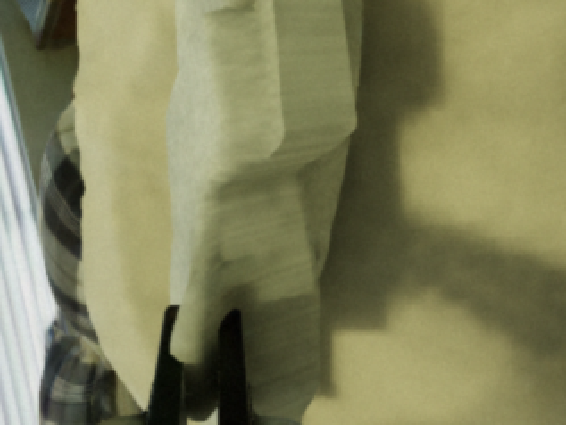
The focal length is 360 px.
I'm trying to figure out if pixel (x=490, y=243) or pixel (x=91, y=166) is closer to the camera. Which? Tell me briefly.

Pixel (x=490, y=243), I think.

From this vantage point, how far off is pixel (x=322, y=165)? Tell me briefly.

Around 6.3 inches.

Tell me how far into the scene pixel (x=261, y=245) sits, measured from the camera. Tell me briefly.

Roughly 4.1 inches.

